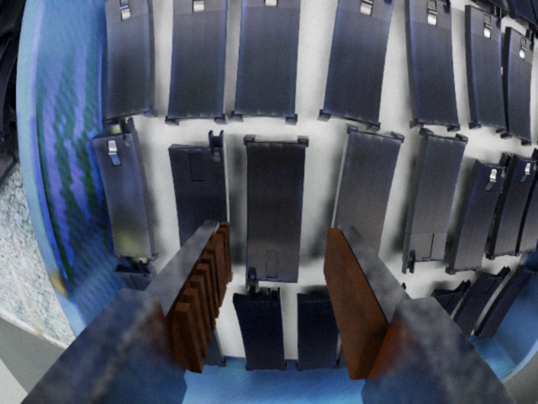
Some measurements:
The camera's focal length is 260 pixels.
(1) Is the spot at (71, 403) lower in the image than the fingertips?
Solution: yes
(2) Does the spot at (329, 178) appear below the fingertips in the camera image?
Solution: no
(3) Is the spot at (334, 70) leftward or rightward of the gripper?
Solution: right
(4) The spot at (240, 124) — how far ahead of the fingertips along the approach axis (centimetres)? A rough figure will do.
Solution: ~3 centimetres
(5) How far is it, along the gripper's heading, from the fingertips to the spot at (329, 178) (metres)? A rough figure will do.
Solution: ~0.03 metres
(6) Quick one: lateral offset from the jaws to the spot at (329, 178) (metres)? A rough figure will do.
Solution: right 0.02 metres
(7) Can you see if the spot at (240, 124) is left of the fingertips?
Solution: yes
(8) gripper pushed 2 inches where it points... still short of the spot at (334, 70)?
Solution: no
